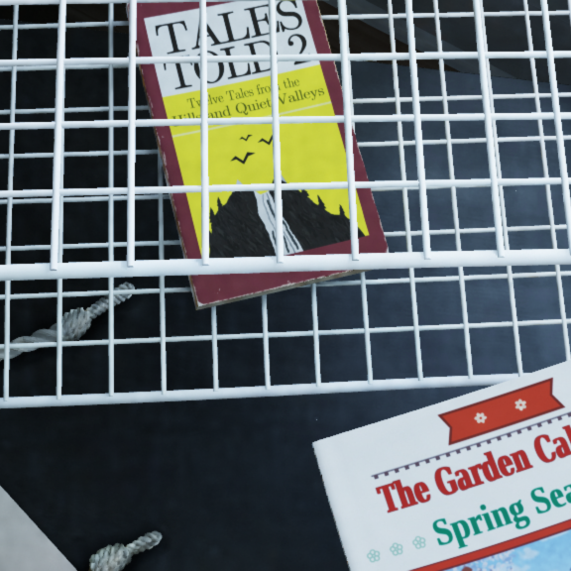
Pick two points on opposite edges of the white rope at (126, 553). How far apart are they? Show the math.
Actual size ≈ 4.7 cm
Opposite edges: (89, 565), (158, 543)
Size in pixels = √((158 − 89)² + (565 − 543)²) = 72 px
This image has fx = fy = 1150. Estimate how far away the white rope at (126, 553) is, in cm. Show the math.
Depth = focal length × actual size / size in pixels = 1150 × 4.7 / 72 = 75.1 cm
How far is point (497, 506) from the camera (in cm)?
39.4
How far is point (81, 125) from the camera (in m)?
0.43
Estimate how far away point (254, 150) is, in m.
0.62
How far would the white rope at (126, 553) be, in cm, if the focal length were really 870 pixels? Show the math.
Depth = focal length × actual size / size in pixels = 870 × 4.7 / 72 = 56.8 cm
